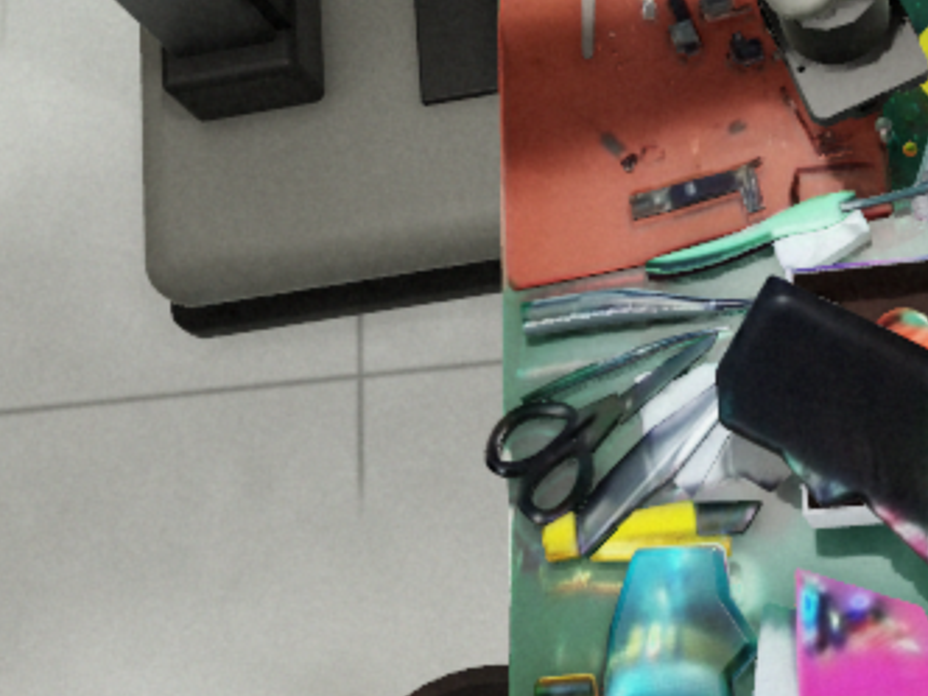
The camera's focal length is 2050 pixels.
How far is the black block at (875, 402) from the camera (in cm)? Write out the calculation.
Real size: about 9.9 cm
Endpoints: (819, 502), (911, 339)
Size in pixels = sqrt((911 - 819)^2 + (502 - 339)^2) = 187 px
Depth = focal length * real size / size in pixels = 2050 * 9.9 / 187 = 108.5 cm
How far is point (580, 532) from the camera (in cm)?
112.8
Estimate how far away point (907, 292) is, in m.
1.135
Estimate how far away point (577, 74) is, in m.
1.212
